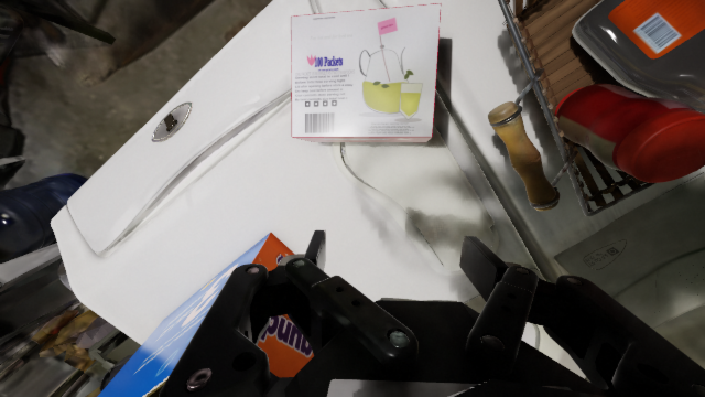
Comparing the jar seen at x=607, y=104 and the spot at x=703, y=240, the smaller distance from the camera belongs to the jar seen at x=607, y=104.
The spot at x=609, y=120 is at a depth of two hundred forty-seven millimetres.
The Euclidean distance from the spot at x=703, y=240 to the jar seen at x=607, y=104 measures two hundred fifty-six millimetres.
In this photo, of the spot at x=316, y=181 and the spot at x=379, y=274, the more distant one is the spot at x=379, y=274.
